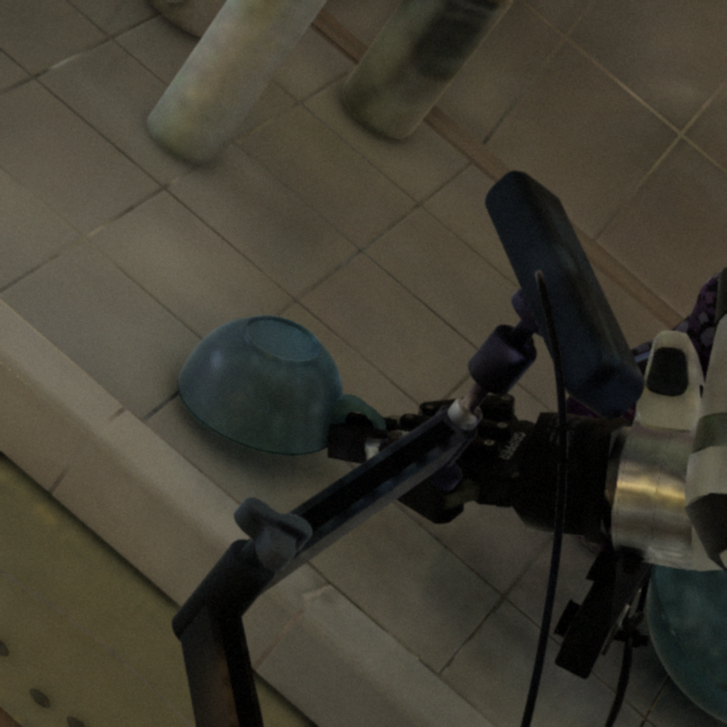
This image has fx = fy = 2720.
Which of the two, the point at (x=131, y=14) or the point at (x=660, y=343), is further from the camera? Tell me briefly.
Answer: That would be the point at (x=131, y=14).
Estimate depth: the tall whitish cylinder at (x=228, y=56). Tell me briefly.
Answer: Roughly 1.78 metres from the viewpoint.
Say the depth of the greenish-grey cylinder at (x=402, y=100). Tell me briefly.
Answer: Somewhere near 2.00 metres.
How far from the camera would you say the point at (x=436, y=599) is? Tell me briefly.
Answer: 1.62 metres or so.
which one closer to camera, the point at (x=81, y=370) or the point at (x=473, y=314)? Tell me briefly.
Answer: It looks like the point at (x=81, y=370) is nearer.
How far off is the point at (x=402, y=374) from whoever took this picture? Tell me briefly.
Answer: Roughly 1.79 metres.
